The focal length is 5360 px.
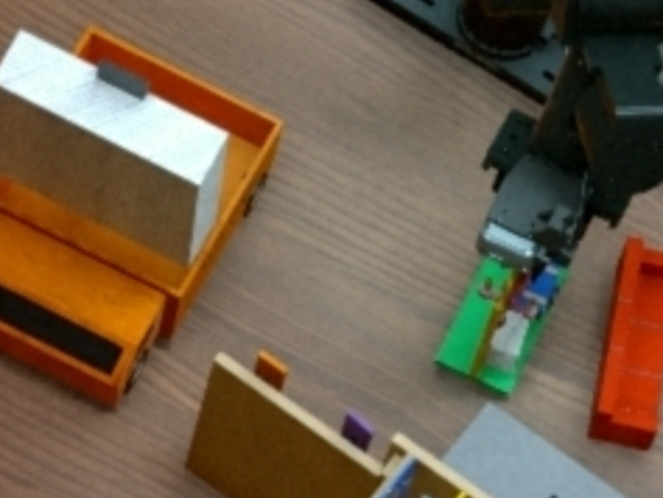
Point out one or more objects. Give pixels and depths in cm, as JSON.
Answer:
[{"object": "white box", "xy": [138, 130], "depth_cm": 355.4}, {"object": "long red toy", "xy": [639, 351], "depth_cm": 383.2}]

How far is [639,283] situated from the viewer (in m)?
3.858

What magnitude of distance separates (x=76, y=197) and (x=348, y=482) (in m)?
0.274

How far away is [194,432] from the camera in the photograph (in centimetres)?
370.9

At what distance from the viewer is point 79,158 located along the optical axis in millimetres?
3607

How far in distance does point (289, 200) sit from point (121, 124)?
341mm

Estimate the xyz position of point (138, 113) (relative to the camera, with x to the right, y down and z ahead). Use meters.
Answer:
(-0.128, -0.090, 3.558)

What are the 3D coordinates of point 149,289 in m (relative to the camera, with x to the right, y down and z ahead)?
(-0.127, 0.028, 3.740)

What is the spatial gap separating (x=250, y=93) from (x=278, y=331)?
7.71 inches

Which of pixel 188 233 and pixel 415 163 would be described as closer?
pixel 188 233

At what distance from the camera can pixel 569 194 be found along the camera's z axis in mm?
3625

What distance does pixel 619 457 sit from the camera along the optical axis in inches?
150.11

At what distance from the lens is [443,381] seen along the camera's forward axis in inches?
150.45

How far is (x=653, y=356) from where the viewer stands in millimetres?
3831

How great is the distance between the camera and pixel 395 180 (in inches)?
153.35

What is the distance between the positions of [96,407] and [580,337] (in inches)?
14.07
